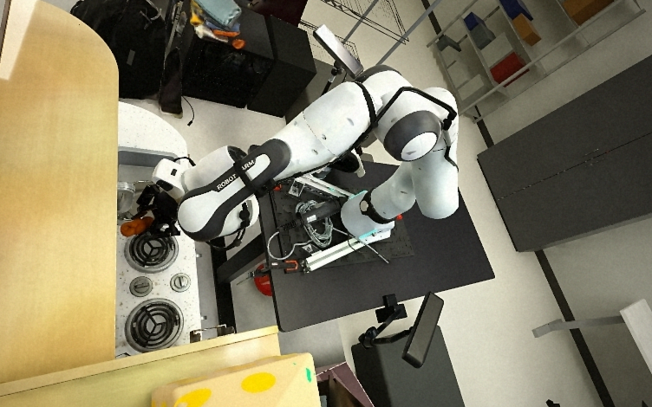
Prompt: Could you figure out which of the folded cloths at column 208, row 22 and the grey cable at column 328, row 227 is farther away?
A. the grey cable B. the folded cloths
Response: B.

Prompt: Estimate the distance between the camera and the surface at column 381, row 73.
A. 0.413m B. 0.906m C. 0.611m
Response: C.

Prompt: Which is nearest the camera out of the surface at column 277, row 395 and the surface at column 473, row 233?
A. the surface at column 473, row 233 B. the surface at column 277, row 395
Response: B.

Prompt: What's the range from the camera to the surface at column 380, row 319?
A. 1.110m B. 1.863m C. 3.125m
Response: A.

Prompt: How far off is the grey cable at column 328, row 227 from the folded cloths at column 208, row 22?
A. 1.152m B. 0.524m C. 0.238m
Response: A.

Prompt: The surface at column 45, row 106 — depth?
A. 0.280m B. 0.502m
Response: B.

